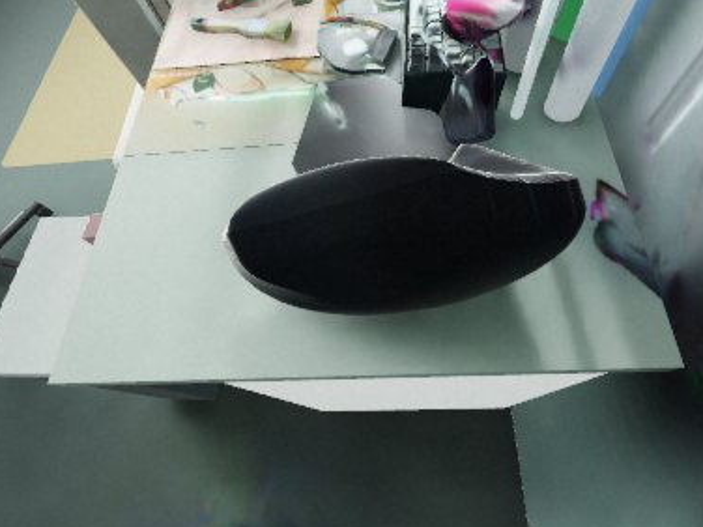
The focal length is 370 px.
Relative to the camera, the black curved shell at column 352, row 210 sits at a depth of 28.2 centimetres.
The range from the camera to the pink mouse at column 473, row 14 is 44.5 centimetres.
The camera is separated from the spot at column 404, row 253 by 28.4 centimetres.
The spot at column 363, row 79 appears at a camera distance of 56.9 centimetres.
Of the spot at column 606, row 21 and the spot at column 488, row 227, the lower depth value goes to the spot at column 488, row 227.
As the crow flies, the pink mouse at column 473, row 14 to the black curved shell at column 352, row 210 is 33.9 centimetres.
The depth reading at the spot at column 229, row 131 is 59.6 centimetres.
